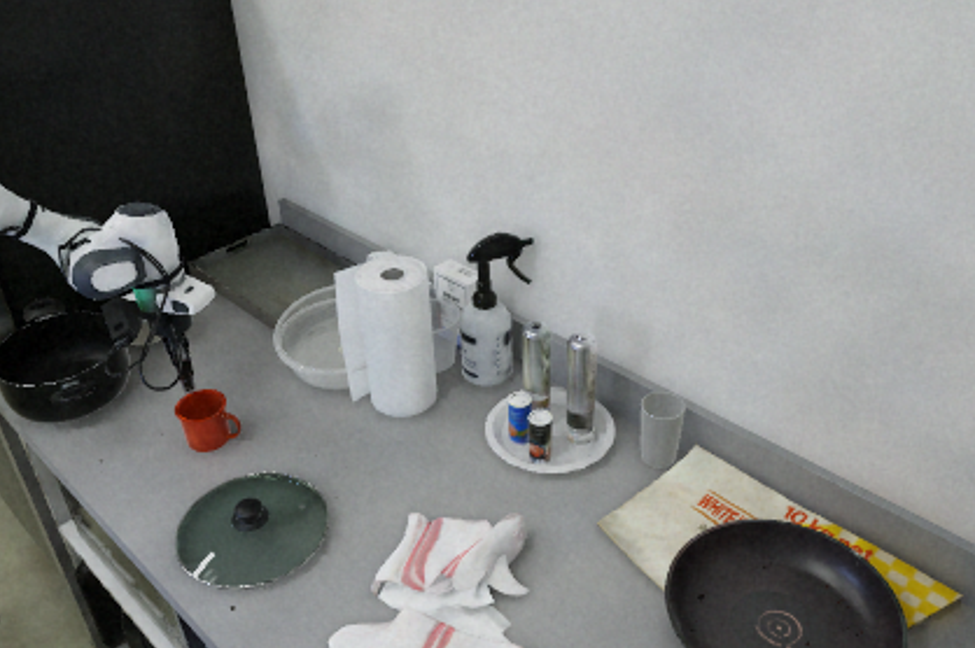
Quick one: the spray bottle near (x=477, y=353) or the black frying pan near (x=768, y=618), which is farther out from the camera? The spray bottle is farther.
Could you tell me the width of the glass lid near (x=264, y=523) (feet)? Around 0.8 ft across.
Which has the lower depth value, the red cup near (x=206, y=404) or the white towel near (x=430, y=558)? The closer one is the white towel.
